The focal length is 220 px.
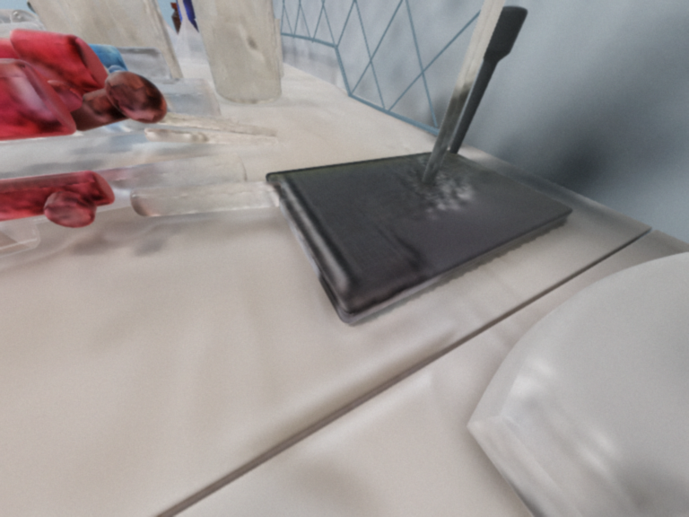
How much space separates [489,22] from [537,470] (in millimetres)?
129

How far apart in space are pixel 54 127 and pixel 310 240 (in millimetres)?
84

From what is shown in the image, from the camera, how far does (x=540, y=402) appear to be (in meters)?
0.041

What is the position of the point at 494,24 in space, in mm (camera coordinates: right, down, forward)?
(54, -85, 79)

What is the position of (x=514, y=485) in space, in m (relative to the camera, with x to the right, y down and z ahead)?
(0.033, 0.043, 0.042)

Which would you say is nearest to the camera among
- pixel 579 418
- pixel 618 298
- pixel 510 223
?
pixel 579 418

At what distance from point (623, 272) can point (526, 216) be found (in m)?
0.043

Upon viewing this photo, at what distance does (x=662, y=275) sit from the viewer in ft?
0.230

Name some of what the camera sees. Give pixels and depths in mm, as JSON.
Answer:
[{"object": "retort stand", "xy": [396, 249], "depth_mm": 82}, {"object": "glass beaker", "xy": [232, 65], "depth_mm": 218}]

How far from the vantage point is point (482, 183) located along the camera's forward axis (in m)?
0.130

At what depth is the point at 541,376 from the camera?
45 millimetres

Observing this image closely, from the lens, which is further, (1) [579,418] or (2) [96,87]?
(2) [96,87]

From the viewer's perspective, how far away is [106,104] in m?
0.079

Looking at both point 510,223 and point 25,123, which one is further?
point 510,223

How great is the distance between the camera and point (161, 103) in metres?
0.084

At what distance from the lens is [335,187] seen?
4.43 inches

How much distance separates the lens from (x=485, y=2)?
3.02 inches

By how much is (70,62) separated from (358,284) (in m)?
0.121
